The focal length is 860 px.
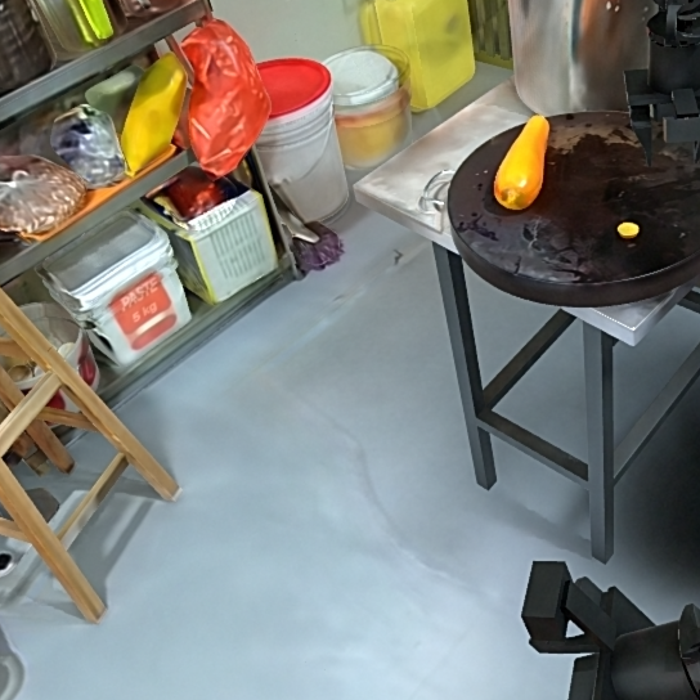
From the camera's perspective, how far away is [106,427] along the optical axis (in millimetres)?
1638

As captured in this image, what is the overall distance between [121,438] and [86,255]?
1.552ft

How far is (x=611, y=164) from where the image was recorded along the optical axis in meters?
1.074

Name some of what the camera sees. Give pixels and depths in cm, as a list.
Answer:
- red plastic bag (223, 143): 177.2 cm

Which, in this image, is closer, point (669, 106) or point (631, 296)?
point (669, 106)

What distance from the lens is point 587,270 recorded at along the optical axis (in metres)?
0.952

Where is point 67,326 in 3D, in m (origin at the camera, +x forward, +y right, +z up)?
(2.004, -0.637, 0.060)

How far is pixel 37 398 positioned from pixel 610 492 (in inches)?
37.82

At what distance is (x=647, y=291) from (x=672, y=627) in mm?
476

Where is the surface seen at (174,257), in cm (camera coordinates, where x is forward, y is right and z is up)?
(196.0, -39.3, 21.2)

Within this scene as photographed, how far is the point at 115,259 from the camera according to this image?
1894 mm

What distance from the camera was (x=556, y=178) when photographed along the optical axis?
3.534ft

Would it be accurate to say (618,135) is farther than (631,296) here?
Yes

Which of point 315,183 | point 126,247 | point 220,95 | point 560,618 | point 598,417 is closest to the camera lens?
point 560,618

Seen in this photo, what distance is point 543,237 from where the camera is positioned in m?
1.005

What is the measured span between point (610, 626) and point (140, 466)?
4.262ft

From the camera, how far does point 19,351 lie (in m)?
1.529

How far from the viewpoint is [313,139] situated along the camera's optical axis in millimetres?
2190
